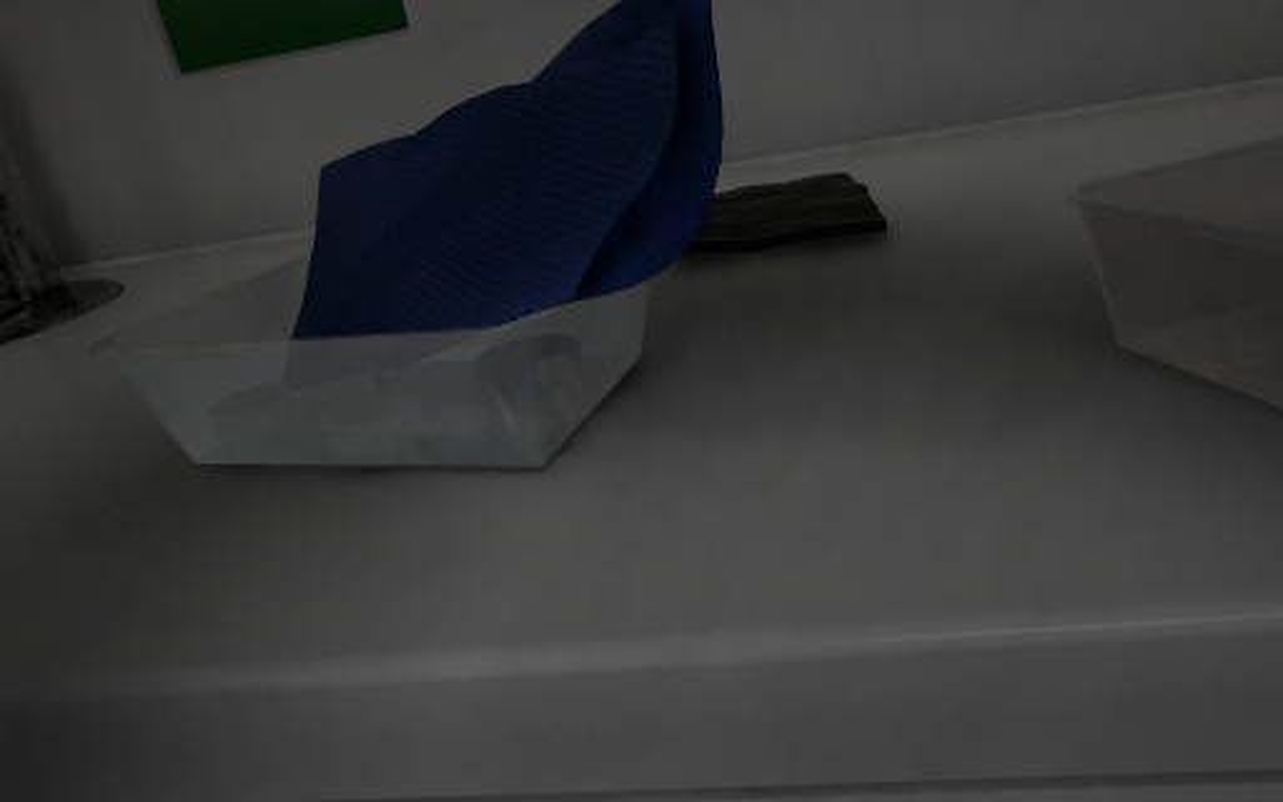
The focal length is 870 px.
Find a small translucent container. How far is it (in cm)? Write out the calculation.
Location: (259, 394)
Endpoints: (90, 355), (631, 370)
Span in pixels = √((631 − 90)² + (370 − 355)²) = 541 px
Actual span ≈ 16.9 cm
Distance from the camera = focal length × actual span ÷ span in pixels = 870 × 16.9 ÷ 541 = 27.2 cm
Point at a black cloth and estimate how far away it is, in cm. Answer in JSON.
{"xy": [735, 224], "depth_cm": 47.0}
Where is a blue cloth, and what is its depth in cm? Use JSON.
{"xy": [427, 219], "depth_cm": 30.4}
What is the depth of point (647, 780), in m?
0.185
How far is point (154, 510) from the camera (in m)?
0.274
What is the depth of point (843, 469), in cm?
22.3
